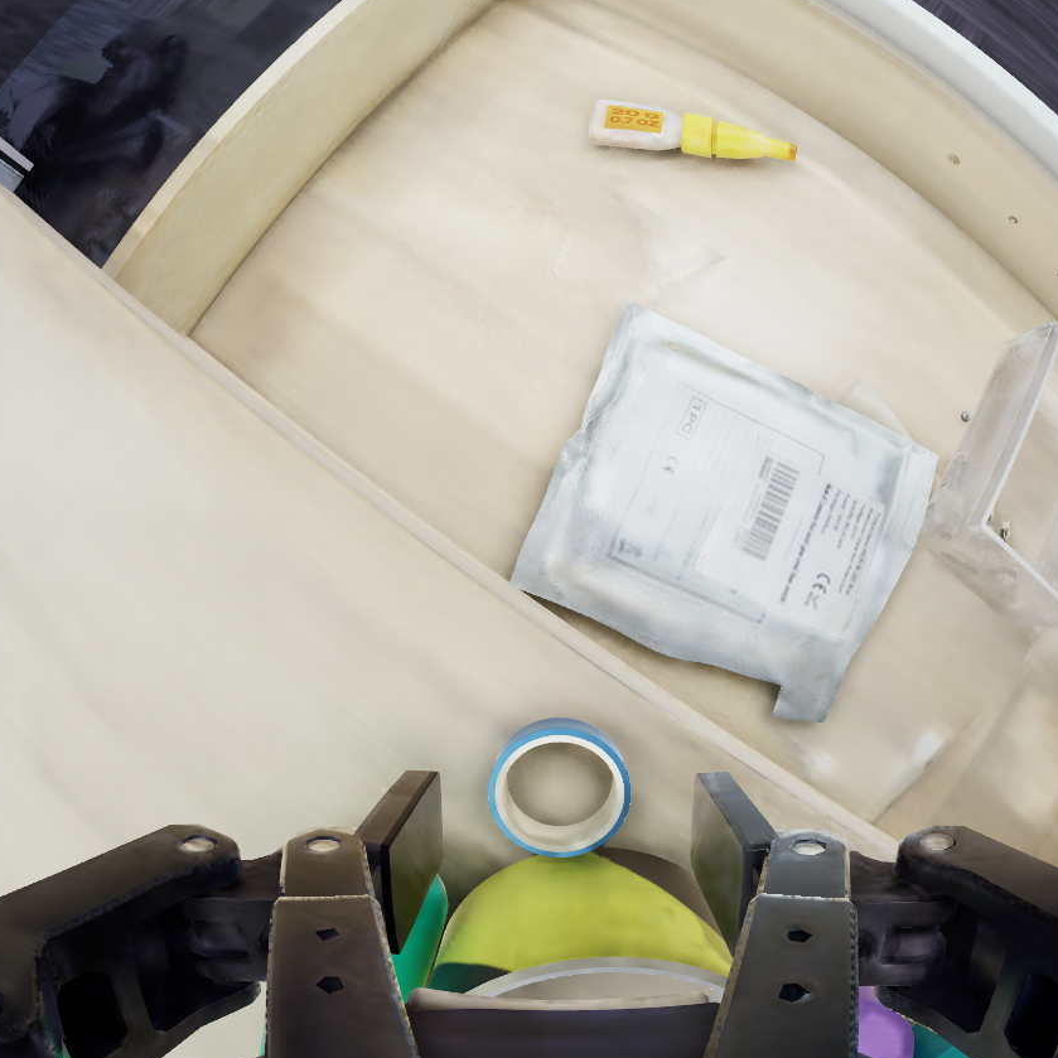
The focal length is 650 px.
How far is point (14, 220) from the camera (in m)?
0.17
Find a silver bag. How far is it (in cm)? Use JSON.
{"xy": [782, 517], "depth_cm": 30.2}
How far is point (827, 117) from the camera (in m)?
0.32
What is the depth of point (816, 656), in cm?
30.0
